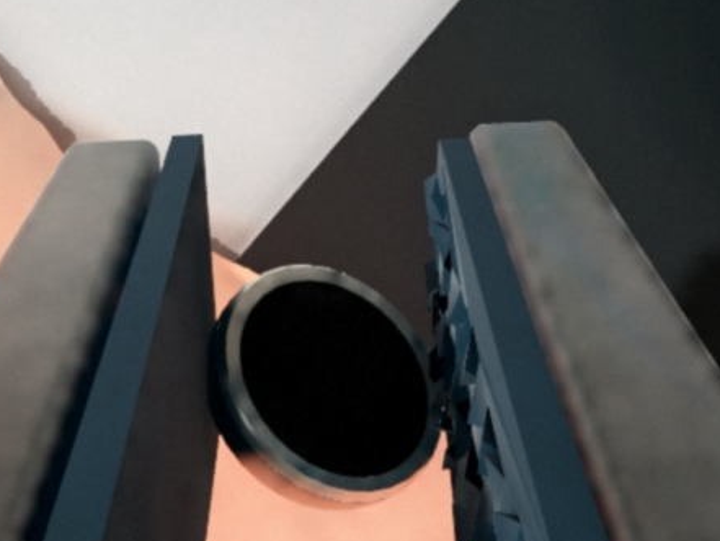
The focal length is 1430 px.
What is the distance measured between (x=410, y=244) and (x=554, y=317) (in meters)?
0.101

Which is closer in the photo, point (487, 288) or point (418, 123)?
point (487, 288)

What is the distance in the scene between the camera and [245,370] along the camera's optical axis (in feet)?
0.287

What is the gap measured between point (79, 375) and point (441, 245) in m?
0.027

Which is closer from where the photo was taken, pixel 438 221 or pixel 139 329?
pixel 139 329

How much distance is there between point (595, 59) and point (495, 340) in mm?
114

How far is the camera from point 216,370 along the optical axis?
0.087 metres

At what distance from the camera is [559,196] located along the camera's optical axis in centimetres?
7.9

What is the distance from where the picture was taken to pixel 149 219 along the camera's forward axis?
0.253ft

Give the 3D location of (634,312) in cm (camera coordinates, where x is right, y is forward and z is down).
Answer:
(1.2, 6.5, 0.2)

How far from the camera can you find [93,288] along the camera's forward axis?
6.9cm

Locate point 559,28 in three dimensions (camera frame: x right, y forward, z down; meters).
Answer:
(0.024, 0.174, -0.029)

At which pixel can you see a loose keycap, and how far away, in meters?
[293,342], 0.091 meters

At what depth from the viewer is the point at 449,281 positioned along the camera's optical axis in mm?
79

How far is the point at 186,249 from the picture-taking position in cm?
7.9

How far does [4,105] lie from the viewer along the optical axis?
0.177m

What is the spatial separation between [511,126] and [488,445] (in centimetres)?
3.6

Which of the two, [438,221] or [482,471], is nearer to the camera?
[482,471]
